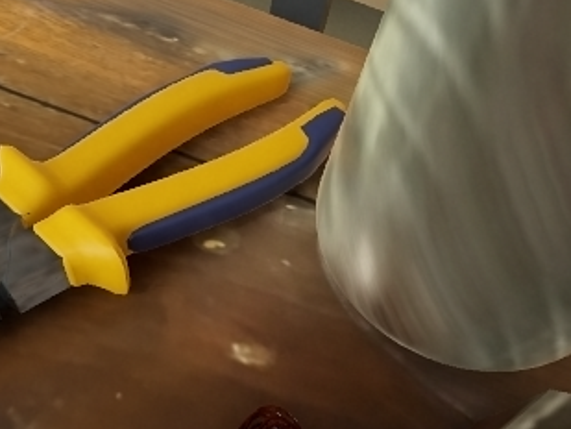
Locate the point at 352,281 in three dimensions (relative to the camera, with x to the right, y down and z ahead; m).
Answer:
(0.020, 0.024, 0.130)

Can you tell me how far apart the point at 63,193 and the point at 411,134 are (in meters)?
0.10

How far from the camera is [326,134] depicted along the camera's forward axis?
0.576 ft

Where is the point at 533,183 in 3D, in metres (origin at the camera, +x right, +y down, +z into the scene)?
(0.045, -0.003, 0.083)

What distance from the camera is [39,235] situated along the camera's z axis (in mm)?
112

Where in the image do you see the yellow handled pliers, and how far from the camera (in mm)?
(32, 256), 107 mm

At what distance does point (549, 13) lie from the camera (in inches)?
2.92

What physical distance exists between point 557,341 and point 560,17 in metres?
0.08

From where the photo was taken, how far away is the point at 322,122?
0.18m

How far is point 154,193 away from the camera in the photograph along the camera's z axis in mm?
132

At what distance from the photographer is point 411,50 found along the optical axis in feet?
0.33

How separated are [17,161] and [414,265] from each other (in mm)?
115

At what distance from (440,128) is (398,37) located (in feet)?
0.08

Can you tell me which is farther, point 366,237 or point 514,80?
point 366,237

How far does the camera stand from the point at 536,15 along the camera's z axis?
2.98 inches

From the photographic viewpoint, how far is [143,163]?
15.6cm
